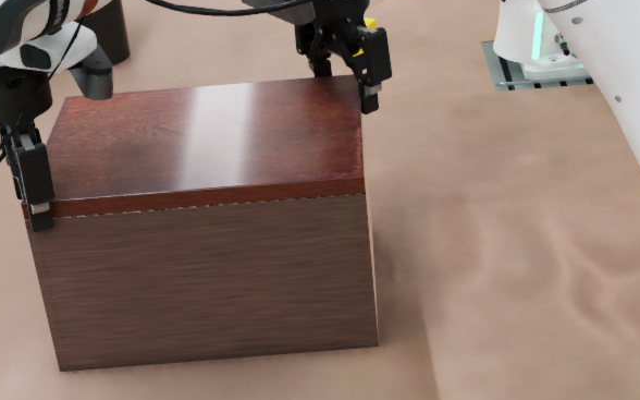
What distance is the brown wooden drawer cabinet at (x=189, y=241) from the camera at? Answer in feet. Round it. Write numbers in words. four feet
Can you tell how far the spot at (x=549, y=63) is from the camera? Answer in feet. Round it. Write numbers in words. six feet
How far are the spot at (x=24, y=77) and the spot at (x=66, y=374) from each other? Answer in feet. Round it. Write numbers in words. one foot
The spot at (x=409, y=339) is how far from the camera? Answer in feet. Round it. Write numbers in words. five feet
Straight-line distance, the spot at (x=549, y=63) to the spot at (x=81, y=354)? Answer in feet. Round it. Write numbers in words. three feet
For this image, determine the depth of the spot at (x=160, y=123). Answer in feet. Round it. Write numbers in words. five feet
please estimate depth for the spot at (x=66, y=374)
Answer in feet. Round it. Write numbers in words. five feet
